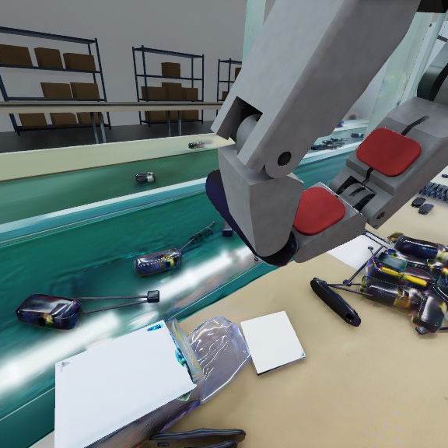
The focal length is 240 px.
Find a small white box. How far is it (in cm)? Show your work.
Position in the image: (281, 338)
Edges: (264, 315), (282, 366)
Apparent size = sqrt((282 - 264)**2 + (366 - 315)**2) = 54 px
Physical size ~ 8.1 cm
Distance = focal length * physical size / apparent size = 240 * 8.1 / 54 = 36.0 cm
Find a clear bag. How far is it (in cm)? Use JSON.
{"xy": [208, 348], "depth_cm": 31.6}
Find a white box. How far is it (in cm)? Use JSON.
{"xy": [119, 402], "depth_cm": 23.4}
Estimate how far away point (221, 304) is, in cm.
42.8
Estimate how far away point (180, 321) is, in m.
0.398
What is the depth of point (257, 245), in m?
0.121
